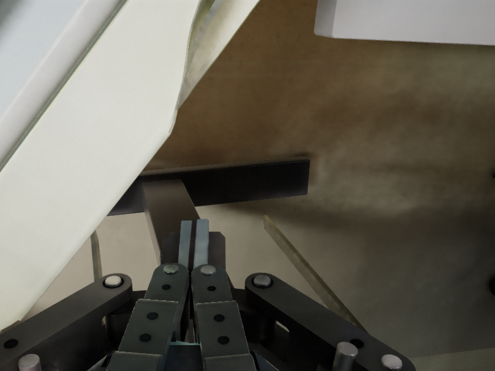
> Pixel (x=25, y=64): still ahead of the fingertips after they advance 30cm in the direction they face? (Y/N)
Y
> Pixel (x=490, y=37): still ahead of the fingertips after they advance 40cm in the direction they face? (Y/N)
N
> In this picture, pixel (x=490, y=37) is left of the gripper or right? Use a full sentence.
To grasp pixel (x=490, y=37), the jaws have to slide right.
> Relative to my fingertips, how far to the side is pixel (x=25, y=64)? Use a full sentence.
Lining my fingers up with pixel (x=25, y=64) takes a sideways move of 19.7cm left.
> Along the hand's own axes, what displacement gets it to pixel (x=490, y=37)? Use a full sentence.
Measured from the fingertips in the gripper frame, pixel (x=490, y=37) lies 19.9cm right, 5.9cm up and 17.1cm forward.
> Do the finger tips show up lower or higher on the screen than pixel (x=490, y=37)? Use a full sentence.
The finger tips are lower in the camera image.
